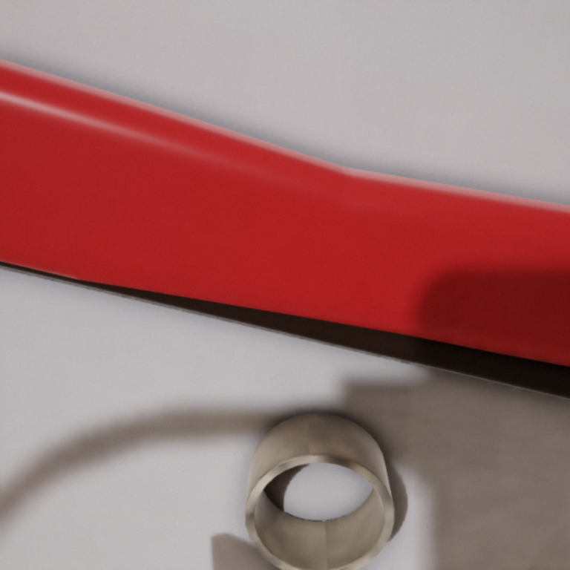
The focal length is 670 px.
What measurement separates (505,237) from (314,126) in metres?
0.03

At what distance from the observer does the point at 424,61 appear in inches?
4.00

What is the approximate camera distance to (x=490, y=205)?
0.311ft

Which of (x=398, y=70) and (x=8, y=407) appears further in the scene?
(x=8, y=407)

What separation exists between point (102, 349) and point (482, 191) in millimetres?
70

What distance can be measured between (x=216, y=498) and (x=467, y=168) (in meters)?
0.08

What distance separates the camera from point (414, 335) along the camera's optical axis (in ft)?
0.33

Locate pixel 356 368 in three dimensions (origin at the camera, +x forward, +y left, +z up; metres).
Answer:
(0.119, -0.013, -0.015)

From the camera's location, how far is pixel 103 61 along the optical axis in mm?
103

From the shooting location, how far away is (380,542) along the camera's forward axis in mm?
114

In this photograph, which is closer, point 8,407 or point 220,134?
point 220,134

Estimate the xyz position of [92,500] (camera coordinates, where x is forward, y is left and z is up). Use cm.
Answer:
(12.9, 3.7, -4.2)

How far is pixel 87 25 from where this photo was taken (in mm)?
101

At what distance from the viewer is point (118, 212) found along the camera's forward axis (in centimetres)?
9.4

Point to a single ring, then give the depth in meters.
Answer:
(341,544), 0.122 meters

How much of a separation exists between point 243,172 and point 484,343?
1.73 inches

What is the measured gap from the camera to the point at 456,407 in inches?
4.76

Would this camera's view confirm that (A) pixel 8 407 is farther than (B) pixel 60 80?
Yes
